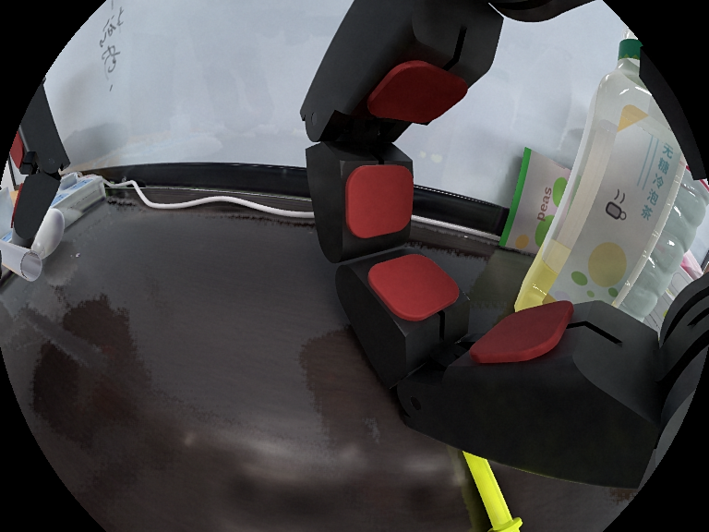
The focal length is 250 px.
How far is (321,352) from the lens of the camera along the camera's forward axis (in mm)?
116

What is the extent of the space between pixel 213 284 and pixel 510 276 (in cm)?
23.5

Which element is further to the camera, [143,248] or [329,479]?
[143,248]

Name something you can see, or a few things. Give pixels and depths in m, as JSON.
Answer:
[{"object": "white cord", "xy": [231, 199], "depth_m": 0.221}]

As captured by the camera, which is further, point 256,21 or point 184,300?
point 256,21

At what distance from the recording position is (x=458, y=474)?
0.071 m

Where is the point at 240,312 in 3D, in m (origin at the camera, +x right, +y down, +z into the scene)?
(-0.063, 0.026, 0.127)

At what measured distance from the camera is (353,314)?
0.108 m

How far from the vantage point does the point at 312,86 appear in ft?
0.285

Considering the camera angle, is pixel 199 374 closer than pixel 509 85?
Yes

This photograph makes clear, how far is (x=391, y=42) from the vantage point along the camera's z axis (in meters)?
0.047

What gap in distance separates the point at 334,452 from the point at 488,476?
0.202 feet

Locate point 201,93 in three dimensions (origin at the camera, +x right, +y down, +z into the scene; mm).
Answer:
(-168, -189, 193)

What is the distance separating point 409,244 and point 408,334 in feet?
0.463

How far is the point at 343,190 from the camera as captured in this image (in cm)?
9.2

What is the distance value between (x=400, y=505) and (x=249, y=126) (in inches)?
12.13

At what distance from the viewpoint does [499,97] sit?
175mm

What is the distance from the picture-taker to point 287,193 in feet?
0.839
